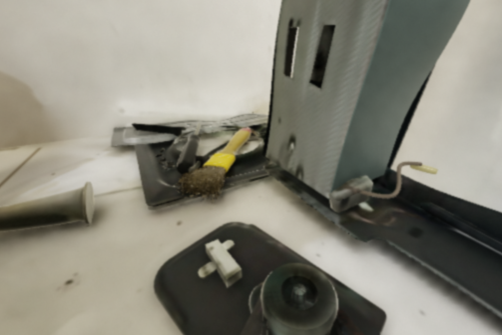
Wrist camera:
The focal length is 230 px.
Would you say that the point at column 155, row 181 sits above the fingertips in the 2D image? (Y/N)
Y.
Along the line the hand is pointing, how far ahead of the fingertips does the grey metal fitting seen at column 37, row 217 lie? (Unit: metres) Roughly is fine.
Approx. 0.09 metres.
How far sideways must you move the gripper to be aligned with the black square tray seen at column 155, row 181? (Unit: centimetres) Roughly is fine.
That's 12 centimetres left.
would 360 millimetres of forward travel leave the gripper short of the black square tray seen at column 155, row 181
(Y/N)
N.
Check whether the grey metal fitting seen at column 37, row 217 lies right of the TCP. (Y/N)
N.
